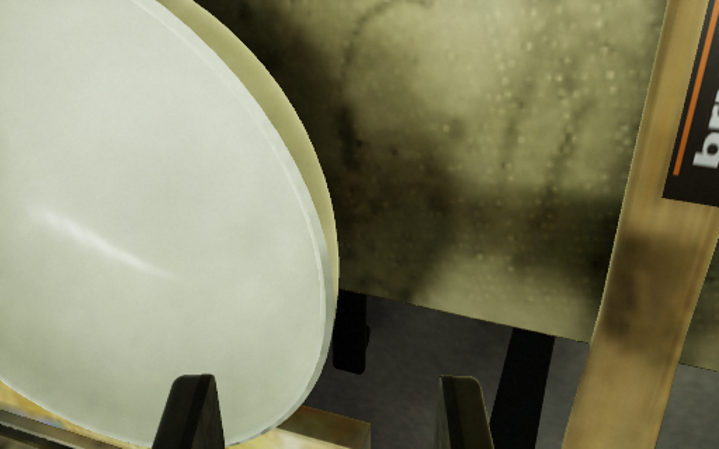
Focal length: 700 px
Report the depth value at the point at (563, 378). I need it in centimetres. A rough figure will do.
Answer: approximately 139 centimetres
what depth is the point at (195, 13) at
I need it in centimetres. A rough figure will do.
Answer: approximately 14 centimetres
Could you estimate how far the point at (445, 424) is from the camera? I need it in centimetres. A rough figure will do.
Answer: approximately 11 centimetres
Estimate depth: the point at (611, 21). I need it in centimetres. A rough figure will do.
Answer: approximately 15 centimetres
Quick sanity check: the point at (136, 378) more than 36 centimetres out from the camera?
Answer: no
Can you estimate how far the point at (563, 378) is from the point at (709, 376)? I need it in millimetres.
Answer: approximately 261 millimetres
